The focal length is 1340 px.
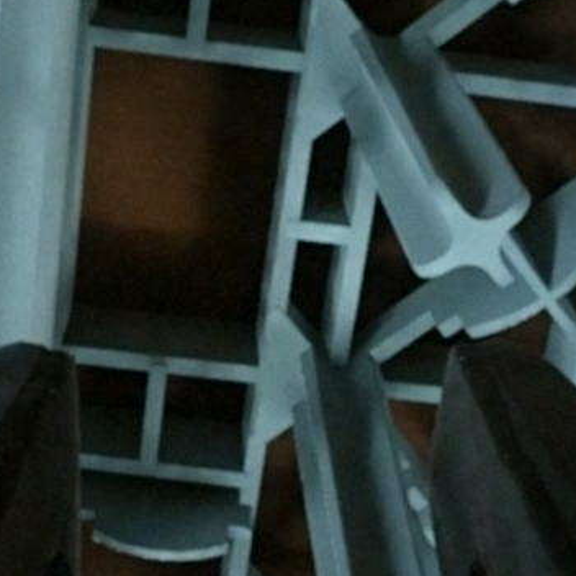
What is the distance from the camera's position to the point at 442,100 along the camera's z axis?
170 mm

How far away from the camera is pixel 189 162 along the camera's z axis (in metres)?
0.227

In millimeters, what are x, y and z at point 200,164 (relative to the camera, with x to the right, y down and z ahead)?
(-15, -21, 227)

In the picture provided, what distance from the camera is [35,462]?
2.52 inches

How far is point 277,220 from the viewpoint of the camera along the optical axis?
0.715 feet

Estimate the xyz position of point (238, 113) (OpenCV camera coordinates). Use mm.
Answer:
(-8, -29, 224)

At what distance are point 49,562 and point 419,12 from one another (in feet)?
0.548

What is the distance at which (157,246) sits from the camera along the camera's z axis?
0.232 metres

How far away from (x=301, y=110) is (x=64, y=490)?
140 millimetres

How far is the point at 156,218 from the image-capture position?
0.755 feet

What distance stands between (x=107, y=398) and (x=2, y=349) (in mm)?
169

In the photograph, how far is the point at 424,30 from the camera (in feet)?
0.666

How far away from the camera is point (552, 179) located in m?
0.231

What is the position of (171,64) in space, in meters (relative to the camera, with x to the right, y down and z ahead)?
(-0.019, -0.037, 0.221)

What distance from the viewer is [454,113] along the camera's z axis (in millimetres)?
163
